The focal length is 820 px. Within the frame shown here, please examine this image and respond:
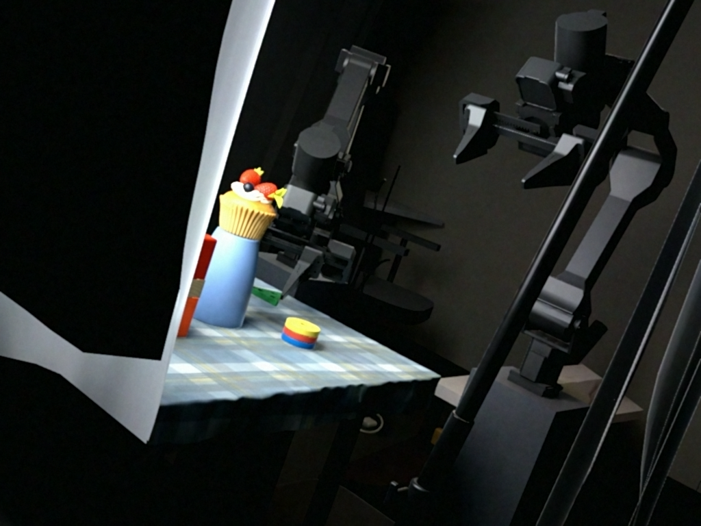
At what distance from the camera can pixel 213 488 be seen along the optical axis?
4.881ft

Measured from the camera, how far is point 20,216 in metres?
0.52

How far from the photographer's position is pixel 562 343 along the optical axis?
1202 millimetres

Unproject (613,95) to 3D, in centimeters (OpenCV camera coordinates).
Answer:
(32.2, -20.5, 99.7)

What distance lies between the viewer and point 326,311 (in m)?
1.50

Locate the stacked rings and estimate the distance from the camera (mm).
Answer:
(300, 325), 983 mm

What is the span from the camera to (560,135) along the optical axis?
0.93 meters

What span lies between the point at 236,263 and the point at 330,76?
127.6cm

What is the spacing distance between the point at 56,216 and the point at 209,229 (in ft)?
4.84

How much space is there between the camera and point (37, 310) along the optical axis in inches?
21.00

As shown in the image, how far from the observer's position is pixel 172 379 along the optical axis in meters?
0.74

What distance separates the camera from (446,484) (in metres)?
1.21

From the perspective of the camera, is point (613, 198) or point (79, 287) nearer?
point (79, 287)

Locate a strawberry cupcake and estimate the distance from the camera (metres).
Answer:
(240, 214), 0.926 metres

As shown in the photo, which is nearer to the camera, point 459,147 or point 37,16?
point 37,16

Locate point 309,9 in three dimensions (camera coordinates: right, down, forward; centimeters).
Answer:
(-9.7, -59.3, 191.2)

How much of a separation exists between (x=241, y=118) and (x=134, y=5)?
4.626 feet

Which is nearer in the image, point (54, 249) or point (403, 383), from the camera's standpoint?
point (54, 249)

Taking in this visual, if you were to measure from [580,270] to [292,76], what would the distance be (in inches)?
40.50
